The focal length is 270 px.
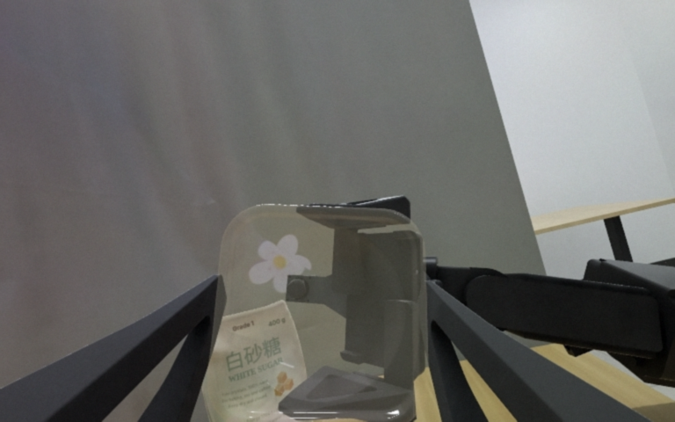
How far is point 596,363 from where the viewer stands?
1.288 feet

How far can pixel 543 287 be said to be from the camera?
0.238 metres

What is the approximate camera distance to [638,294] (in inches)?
8.99

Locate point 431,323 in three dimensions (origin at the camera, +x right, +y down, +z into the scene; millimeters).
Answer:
(34, 41, 97)

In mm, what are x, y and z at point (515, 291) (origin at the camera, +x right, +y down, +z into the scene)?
(157, 71, 240)

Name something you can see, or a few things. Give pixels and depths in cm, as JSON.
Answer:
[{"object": "clear container lid", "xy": [287, 304], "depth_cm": 11.4}]

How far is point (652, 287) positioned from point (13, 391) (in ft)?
1.245

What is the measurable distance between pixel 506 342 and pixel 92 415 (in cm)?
8.8

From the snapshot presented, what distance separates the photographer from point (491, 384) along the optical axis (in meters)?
0.064

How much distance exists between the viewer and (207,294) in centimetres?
9.2

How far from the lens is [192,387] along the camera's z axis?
3.36 inches

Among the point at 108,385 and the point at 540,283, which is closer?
the point at 108,385

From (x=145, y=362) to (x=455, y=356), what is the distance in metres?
0.091

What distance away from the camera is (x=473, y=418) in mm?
81

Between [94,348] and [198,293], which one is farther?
[198,293]

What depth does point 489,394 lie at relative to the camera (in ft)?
1.246

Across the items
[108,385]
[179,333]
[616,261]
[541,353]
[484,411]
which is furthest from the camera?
[541,353]
